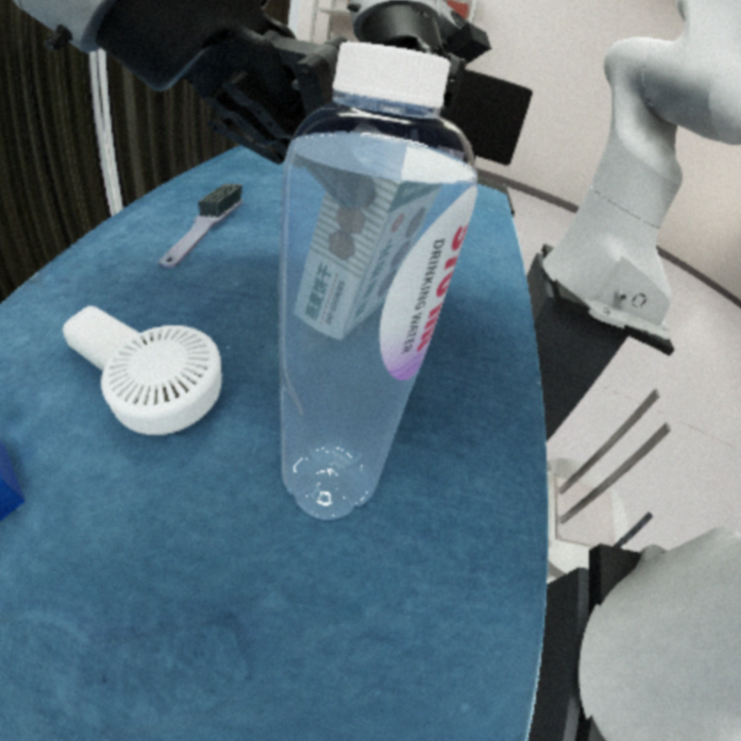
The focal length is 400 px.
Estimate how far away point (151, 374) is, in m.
0.251
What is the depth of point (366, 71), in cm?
7.3
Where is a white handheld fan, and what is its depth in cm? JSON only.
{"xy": [167, 366], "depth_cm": 25.6}
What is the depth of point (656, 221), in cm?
34.6
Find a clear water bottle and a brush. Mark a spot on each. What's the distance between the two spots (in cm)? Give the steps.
Clear water bottle: at (345, 184), depth ≈ 8.7 cm
Brush: at (209, 214), depth ≈ 45.6 cm
Difference in the image plane ≈ 28.6 cm
Depth difference = 45.6 - 8.7 = 36.9 cm
Total distance = √(difference in the image plane² + depth difference²) = √(28.6² + 36.9²) = 46.7 cm
